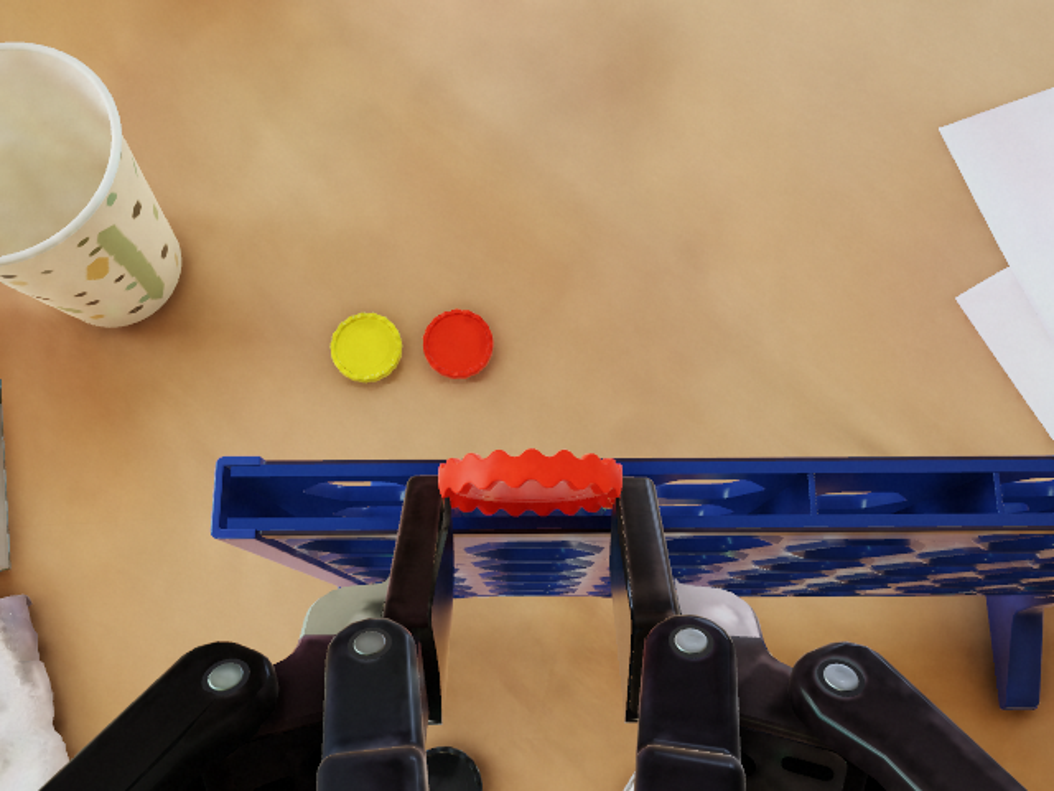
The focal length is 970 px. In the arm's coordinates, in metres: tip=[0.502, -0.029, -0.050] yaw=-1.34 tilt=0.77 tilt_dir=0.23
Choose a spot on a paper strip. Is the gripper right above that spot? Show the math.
Paper strip: pixel (1012, 325)
Going straight down, the gripper lands at: (530, 525)
Gap right in the image: about 0.220 m
Gap up in the image: about 0.124 m
Image right, in the arm's axes = (cos(yaw), sin(yaw)) = (cos(-1.34), sin(-1.34)) = (0.229, -0.973)
Image up, in the arm's axes = (-sin(yaw), cos(yaw)) = (0.973, 0.229)
Move = gap right * image right + gap up * image up = 0.220 * (0.229, -0.973) + 0.124 * (0.973, 0.229) = (0.171, -0.186) m
New position = tip + move = (0.502, -0.029) + (0.171, -0.186) = (0.673, -0.215) m
Length of the move = sqrt(0.171^2 + (-0.186)^2) = 0.253 m
Lined up (within 0.02 m)? 0.253 >= 0.02, so no
